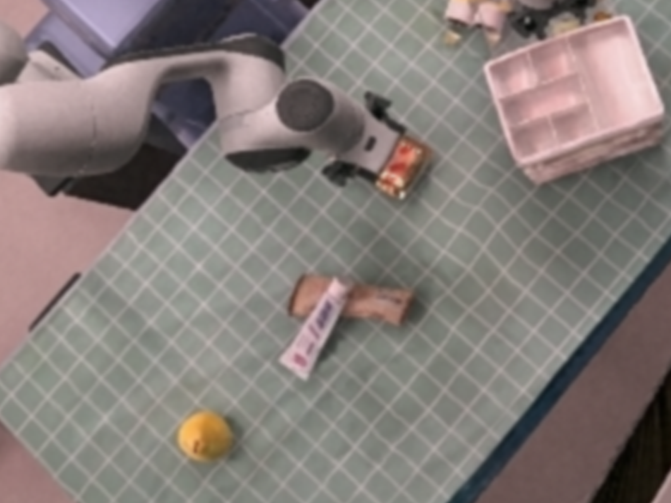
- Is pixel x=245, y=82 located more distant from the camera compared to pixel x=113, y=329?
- no
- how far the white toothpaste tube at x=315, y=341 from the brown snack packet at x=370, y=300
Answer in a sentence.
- The distance of the white toothpaste tube at x=315, y=341 from the brown snack packet at x=370, y=300 is about 11 cm.
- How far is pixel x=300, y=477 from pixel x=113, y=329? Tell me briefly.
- Straight-line distance, pixel x=300, y=477 to pixel x=113, y=329: 39 cm.
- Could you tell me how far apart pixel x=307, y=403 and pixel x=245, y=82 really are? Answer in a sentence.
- The segment joining pixel x=307, y=403 and pixel x=245, y=82 has a length of 58 cm.
